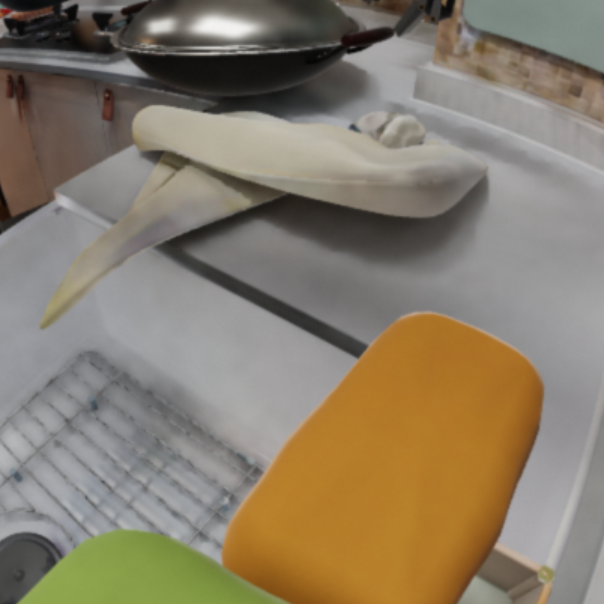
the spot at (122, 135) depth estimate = 95.2 cm
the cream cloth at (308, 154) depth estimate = 43.6 cm
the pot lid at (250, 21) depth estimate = 55.5 cm
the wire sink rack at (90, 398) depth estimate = 56.5 cm
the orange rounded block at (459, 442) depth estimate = 7.3 cm
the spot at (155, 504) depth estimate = 49.4 cm
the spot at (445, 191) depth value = 39.2 cm
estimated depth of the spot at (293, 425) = 49.5 cm
